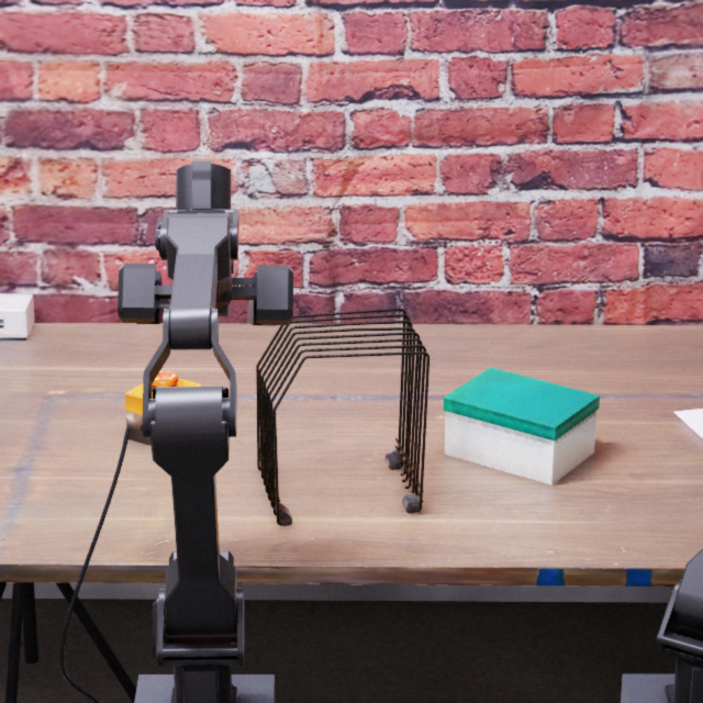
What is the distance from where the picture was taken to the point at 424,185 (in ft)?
9.509

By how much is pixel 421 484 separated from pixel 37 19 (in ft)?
2.988

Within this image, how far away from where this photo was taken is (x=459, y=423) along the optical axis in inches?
99.74

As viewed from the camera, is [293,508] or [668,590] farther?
[668,590]

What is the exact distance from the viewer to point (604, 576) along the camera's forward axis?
229.8cm

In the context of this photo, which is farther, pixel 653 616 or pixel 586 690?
pixel 653 616

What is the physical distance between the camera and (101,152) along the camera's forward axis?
287.8 centimetres

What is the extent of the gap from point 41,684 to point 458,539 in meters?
1.533

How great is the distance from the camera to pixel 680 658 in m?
1.992

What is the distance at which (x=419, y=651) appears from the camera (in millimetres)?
3779

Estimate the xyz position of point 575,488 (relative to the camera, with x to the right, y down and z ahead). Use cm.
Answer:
(27.5, 16.8, 247.9)

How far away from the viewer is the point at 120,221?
292.0 cm

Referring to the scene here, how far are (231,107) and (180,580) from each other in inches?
42.28

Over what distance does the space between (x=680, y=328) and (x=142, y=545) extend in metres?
0.991

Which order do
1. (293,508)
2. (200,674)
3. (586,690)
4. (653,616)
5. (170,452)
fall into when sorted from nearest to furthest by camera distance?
1. (170,452)
2. (200,674)
3. (293,508)
4. (586,690)
5. (653,616)

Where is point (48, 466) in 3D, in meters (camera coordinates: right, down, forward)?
(-0.379, 0.144, 2.528)

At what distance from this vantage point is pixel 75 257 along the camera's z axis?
2942 mm
